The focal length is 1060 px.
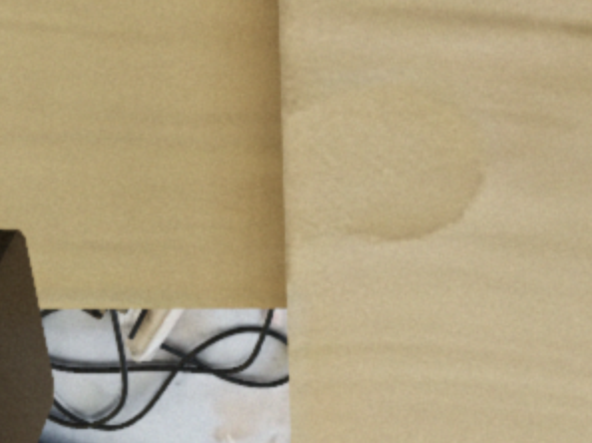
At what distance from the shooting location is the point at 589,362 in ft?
0.640

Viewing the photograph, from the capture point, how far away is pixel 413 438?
8.12 inches

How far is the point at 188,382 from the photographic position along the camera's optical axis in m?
1.272

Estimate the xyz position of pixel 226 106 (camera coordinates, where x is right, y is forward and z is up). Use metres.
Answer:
(-0.012, 0.192, 0.021)

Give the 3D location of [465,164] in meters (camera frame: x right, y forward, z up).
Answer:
(0.028, 0.176, 0.010)

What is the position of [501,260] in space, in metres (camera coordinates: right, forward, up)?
(0.036, 0.185, -0.007)

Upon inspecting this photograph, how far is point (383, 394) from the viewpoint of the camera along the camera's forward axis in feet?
0.660

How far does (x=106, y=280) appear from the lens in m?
0.212

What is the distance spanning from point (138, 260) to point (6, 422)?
0.109 metres

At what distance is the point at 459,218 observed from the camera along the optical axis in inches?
7.13

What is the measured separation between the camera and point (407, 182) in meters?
0.178

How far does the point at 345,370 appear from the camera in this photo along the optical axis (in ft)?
0.652

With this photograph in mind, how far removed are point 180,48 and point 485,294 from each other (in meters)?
0.069

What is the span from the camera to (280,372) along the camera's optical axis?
1.255 metres
